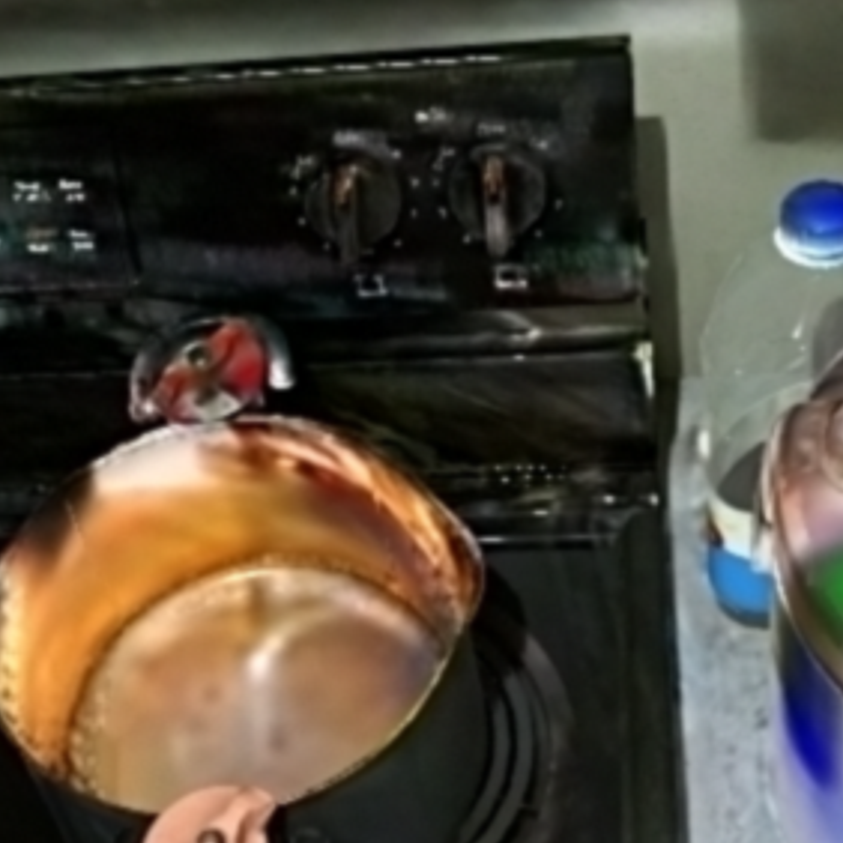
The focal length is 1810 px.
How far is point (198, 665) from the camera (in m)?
0.959
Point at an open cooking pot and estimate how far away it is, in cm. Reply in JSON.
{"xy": [318, 721], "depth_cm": 92.7}
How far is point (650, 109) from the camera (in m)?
1.025
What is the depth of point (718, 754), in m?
0.962
